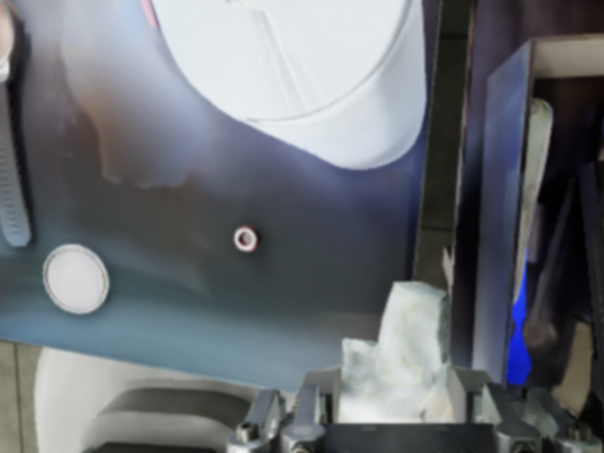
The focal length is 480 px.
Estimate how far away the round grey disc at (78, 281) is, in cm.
29.3
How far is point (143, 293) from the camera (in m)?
0.303
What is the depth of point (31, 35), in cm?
28.2
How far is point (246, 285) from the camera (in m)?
0.292
